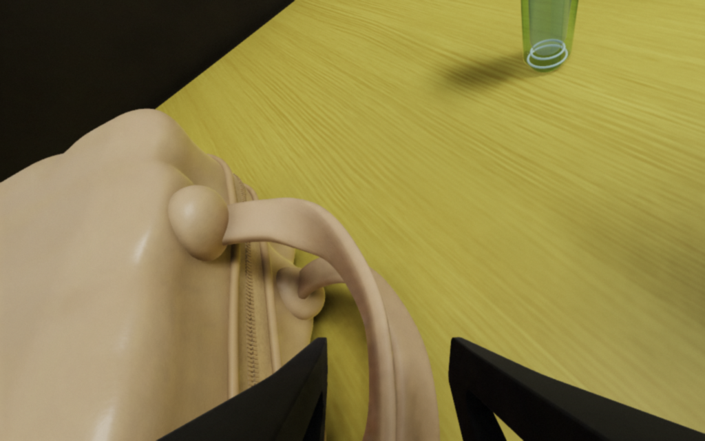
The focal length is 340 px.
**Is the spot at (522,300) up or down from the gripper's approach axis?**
down

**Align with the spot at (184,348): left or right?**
left

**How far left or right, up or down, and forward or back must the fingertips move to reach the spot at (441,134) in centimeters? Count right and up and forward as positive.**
+6.3, +6.3, +20.0

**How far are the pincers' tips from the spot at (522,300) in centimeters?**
12.3

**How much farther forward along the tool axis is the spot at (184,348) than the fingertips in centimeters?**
1.4

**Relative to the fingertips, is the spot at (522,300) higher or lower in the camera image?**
higher

